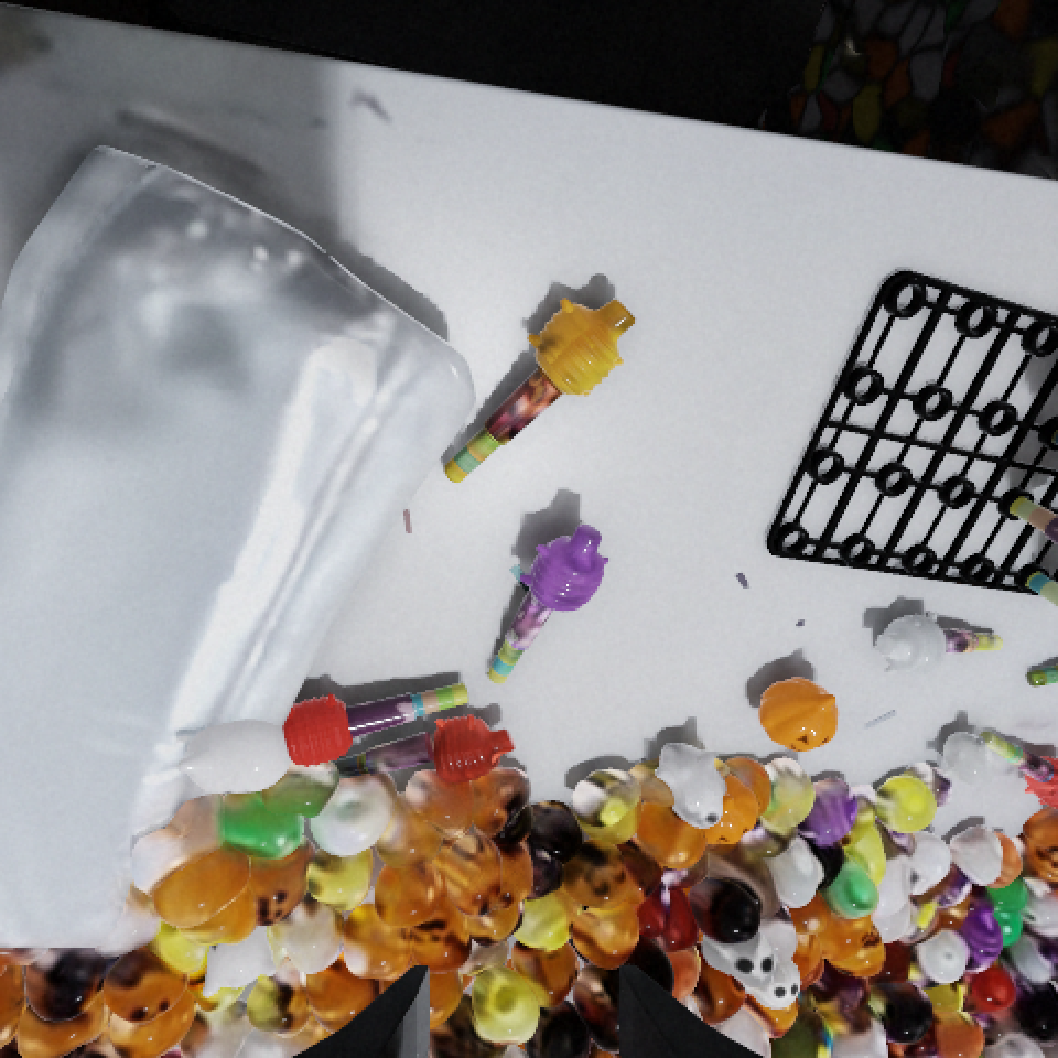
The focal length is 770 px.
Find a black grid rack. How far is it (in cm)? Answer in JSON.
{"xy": [891, 292], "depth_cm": 29.3}
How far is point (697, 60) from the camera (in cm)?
69.6
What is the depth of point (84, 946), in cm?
32.8
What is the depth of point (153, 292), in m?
0.22
